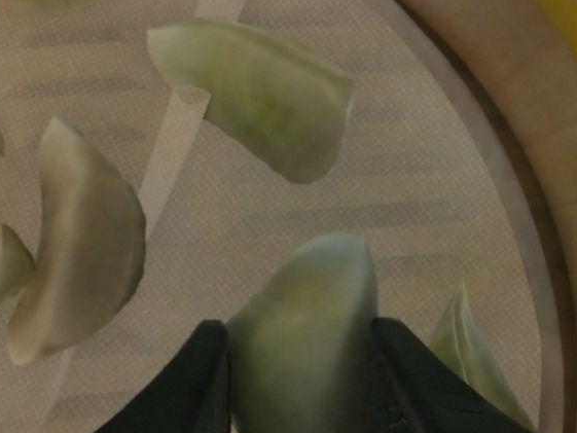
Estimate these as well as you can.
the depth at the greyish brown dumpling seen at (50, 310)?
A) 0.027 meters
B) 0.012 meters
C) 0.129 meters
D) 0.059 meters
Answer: C
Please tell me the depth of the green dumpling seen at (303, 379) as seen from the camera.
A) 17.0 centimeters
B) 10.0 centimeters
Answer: B
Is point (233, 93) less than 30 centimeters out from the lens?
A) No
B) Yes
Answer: B
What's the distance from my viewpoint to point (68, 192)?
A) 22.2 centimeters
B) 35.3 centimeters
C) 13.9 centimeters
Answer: C
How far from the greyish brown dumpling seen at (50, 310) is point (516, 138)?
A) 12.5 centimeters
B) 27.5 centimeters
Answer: A
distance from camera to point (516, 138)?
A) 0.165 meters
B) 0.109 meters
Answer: A
